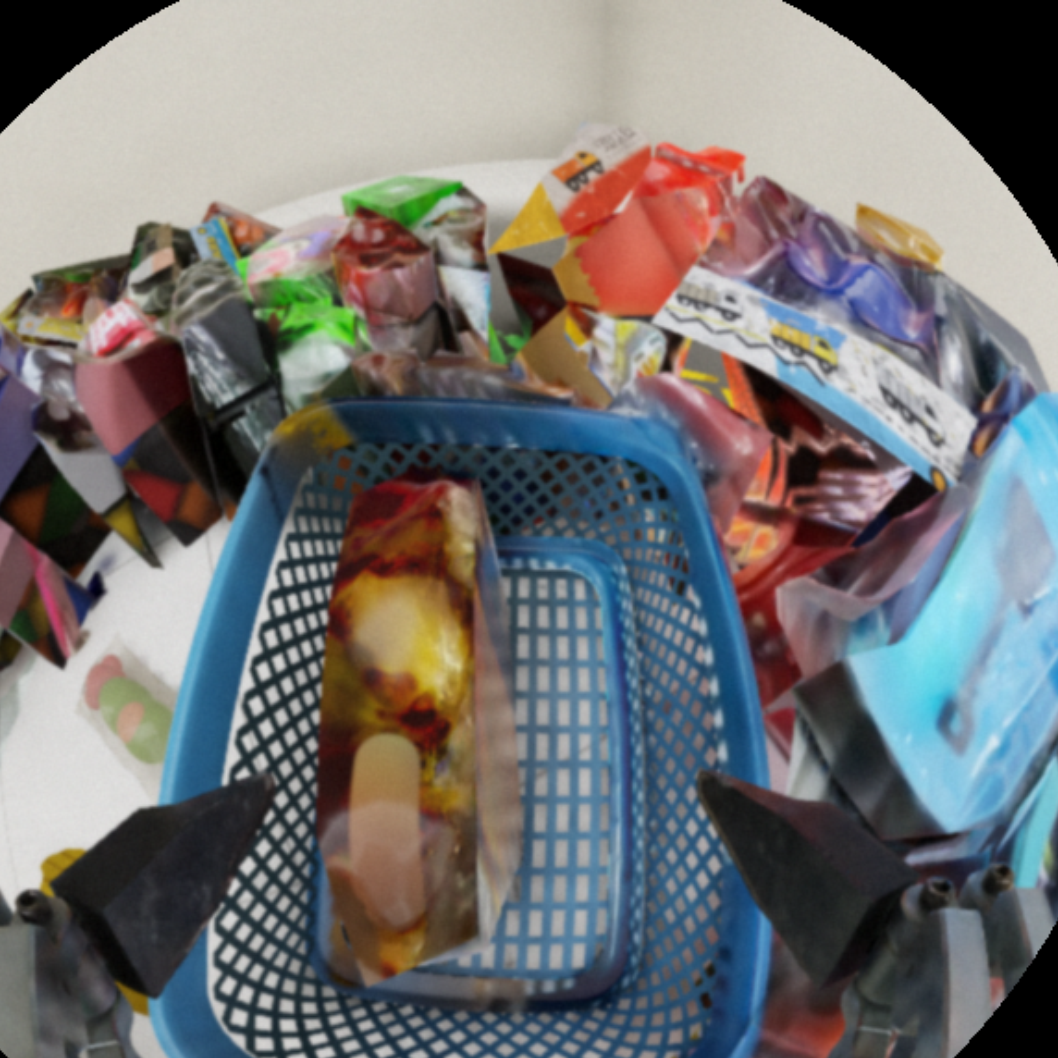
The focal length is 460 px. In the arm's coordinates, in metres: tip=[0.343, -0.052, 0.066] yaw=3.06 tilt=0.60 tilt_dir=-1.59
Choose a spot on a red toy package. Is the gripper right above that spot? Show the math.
Red toy package: pixel (696, 191)
Spot straight below the gripper: (493, 796)
Error right in the picture ~ 0.144 m
Error up in the picture ~ 0.319 m
Picture right, in the arm's axes = (cos(yaw), sin(yaw)) = (cos(3.06), sin(3.06)) = (-0.997, 0.082)
Picture up, in the arm's axes = (-sin(yaw), cos(yaw)) = (-0.082, -0.997)
Move = error right * picture right + error up * picture up = 0.144 * (-0.997, 0.082) + 0.319 * (-0.082, -0.997) = (-0.170, -0.306) m
Goal = tip + move = (0.343, -0.052) + (-0.170, -0.306) = (0.173, -0.358) m
Length of the move = sqrt((-0.170)**2 + (-0.306)**2) = 0.350 m
Lined up (within 0.02 m)? 0.350 >= 0.02, so no
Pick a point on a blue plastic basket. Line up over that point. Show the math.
Blue plastic basket: pixel (302, 444)
Spot straight below the gripper: (493, 796)
Error right in the picture ~ -0.138 m
Error up in the picture ~ 0.230 m
Picture right, in the arm's axes = (cos(yaw), sin(yaw)) = (cos(3.06), sin(3.06)) = (-0.997, 0.082)
Picture up, in the arm's axes = (-sin(yaw), cos(yaw)) = (-0.082, -0.997)
Move = error right * picture right + error up * picture up = -0.138 * (-0.997, 0.082) + 0.230 * (-0.082, -0.997) = (0.119, -0.241) m
Goal = tip + move = (0.343, -0.052) + (0.119, -0.241) = (0.462, -0.293) m
Length of the move = sqrt(0.119**2 + (-0.241)**2) = 0.269 m
Already lined up (within 0.02 m)? 0.269 >= 0.02, so no
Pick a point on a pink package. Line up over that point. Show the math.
Pink package: pixel (709, 428)
Spot straight below the gripper: (493, 796)
Error right in the picture ~ 0.140 m
Error up in the picture ~ 0.199 m
Picture right, in the arm's axes = (cos(yaw), sin(yaw)) = (cos(3.06), sin(3.06)) = (-0.997, 0.082)
Picture up, in the arm's axes = (-sin(yaw), cos(yaw)) = (-0.082, -0.997)
Move = error right * picture right + error up * picture up = 0.140 * (-0.997, 0.082) + 0.199 * (-0.082, -0.997) = (-0.156, -0.187) m
Goal = tip + move = (0.343, -0.052) + (-0.156, -0.187) = (0.187, -0.239) m
Length of the move = sqrt((-0.156)**2 + (-0.187)**2) = 0.244 m
Already lined up (within 0.02 m)? 0.244 >= 0.02, so no
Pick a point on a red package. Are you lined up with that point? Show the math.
Red package: pixel (124, 359)
Spot straight below the gripper: (493, 796)
Error right in the picture ~ -0.302 m
Error up in the picture ~ 0.284 m
Picture right, in the arm's axes = (cos(yaw), sin(yaw)) = (cos(3.06), sin(3.06)) = (-0.997, 0.082)
Picture up, in the arm's axes = (-sin(yaw), cos(yaw)) = (-0.082, -0.997)
Move = error right * picture right + error up * picture up = -0.302 * (-0.997, 0.082) + 0.284 * (-0.082, -0.997) = (0.278, -0.308) m
Goal = tip + move = (0.343, -0.052) + (0.278, -0.308) = (0.621, -0.360) m
Length of the move = sqrt(0.278**2 + (-0.308)**2) = 0.415 m
Lined up (within 0.02 m)? 0.415 >= 0.02, so no
